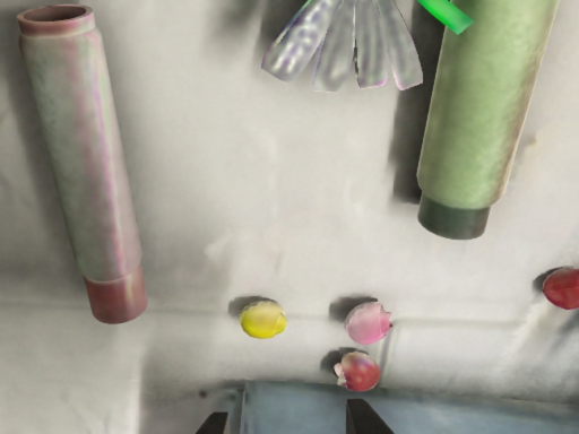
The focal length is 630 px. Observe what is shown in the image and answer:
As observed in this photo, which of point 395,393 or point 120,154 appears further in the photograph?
point 395,393

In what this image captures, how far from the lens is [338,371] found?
0.148m

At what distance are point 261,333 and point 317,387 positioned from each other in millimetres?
26

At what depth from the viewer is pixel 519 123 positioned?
0.107 m

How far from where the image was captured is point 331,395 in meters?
0.152

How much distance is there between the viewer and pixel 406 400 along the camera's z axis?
153 millimetres

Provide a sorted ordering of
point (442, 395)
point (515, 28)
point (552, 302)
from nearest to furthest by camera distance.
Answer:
1. point (515, 28)
2. point (552, 302)
3. point (442, 395)

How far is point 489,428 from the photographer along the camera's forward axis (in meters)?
0.147

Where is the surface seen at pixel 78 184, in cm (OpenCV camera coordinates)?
(-3.7, -0.6, 11.0)

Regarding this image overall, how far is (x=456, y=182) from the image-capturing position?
0.364 feet

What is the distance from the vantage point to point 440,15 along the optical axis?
0.312ft

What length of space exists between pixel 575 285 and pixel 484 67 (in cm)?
5.9

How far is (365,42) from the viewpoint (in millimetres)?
96

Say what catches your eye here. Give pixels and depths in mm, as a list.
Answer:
- pink bead [373,322]: 136 mm
- small red ball [360,364]: 146 mm
- pinkish-grey tube [50,46]: 96 mm

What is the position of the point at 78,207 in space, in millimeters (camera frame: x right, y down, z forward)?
(-38, -2, 112)

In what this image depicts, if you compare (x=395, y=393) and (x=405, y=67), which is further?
(x=395, y=393)

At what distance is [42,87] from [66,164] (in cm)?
1.4

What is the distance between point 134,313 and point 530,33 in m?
0.090
